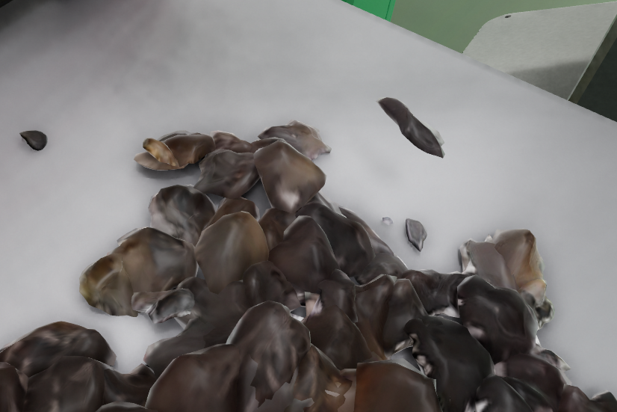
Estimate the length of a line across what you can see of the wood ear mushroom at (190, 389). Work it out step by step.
Physical span ≈ 3.4 cm
Opposite edges: (150, 389), (236, 389)
Apparent span = 236 − 150 = 86 px
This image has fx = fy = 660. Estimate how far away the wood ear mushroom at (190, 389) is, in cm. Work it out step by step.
Distance = focal length × physical span / apparent span = 660 × 3.4 / 86 = 26.1 cm
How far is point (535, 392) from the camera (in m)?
0.262
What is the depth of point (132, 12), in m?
0.436
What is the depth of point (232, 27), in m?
0.430
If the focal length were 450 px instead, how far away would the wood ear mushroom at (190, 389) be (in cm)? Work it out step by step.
Distance = focal length × physical span / apparent span = 450 × 3.4 / 86 = 17.8 cm
